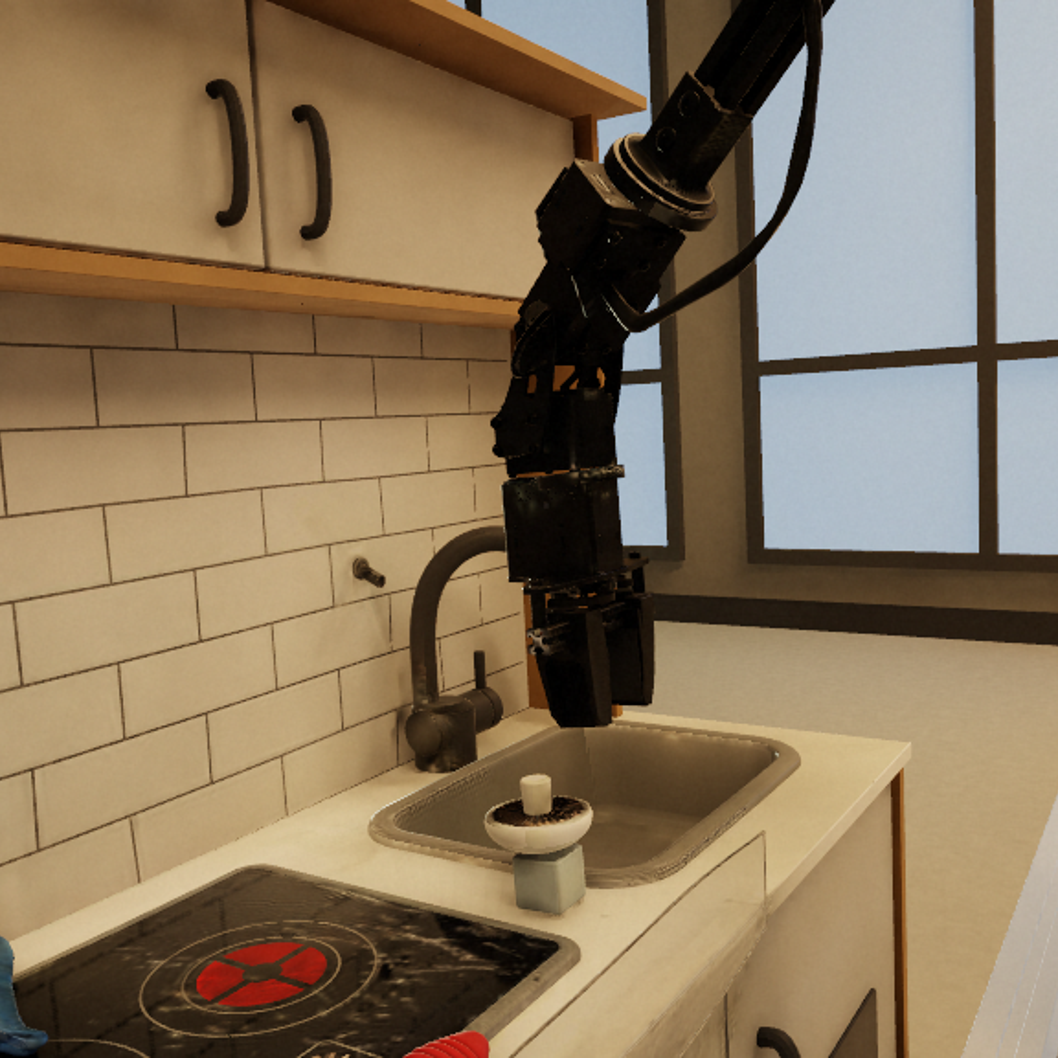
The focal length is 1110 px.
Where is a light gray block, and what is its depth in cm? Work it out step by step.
Location: (546, 886)
Edges: (514, 883), (584, 877)
Apparent size = sqrt((584 - 514)^2 + (883 - 877)^2) = 70 px
Actual size: about 3.1 cm
Distance = focal length * actual size / apparent size = 1110 * 3.1 / 70 = 49.2 cm
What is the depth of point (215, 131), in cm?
49.8
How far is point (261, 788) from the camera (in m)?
0.61
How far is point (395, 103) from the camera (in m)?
0.60
